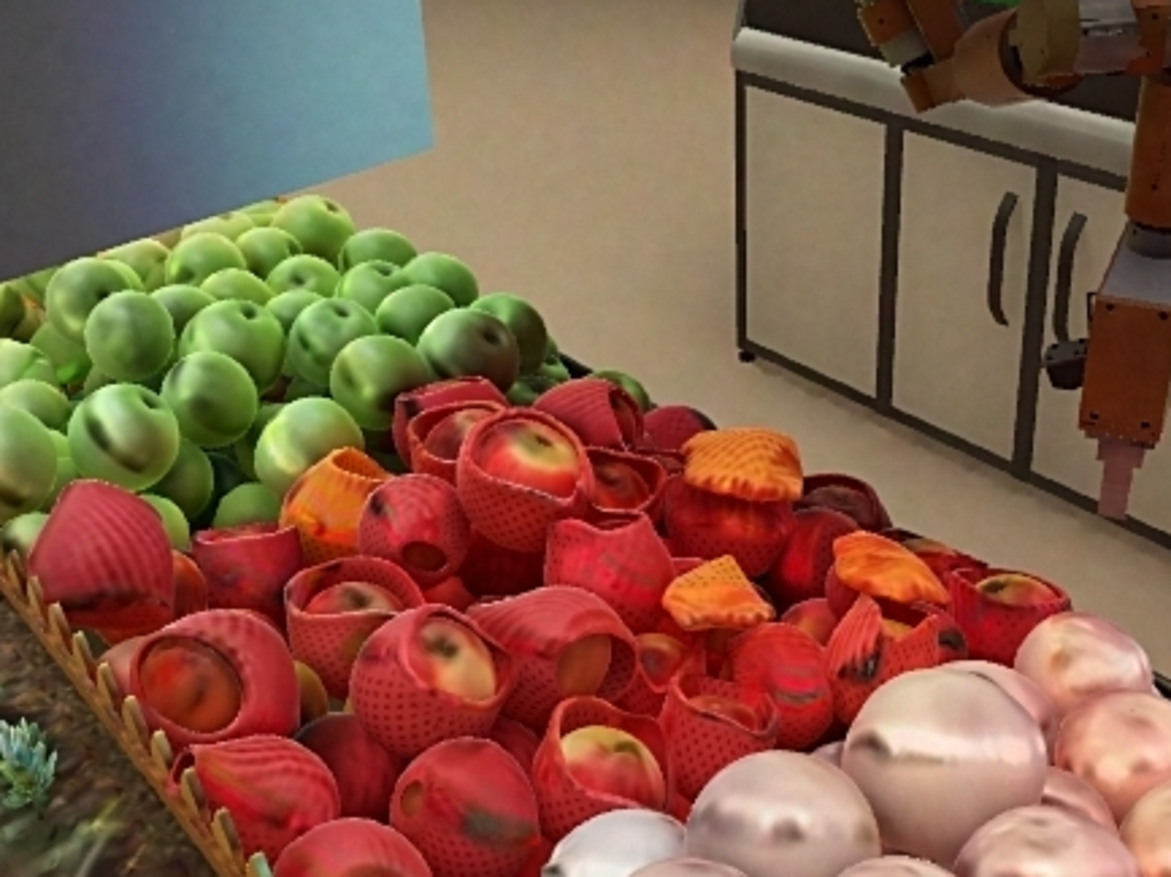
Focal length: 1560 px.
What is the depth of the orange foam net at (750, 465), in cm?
105.8
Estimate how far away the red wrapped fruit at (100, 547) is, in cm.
95.3
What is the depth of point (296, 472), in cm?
112.9
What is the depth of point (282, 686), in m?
0.85
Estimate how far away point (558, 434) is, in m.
1.03
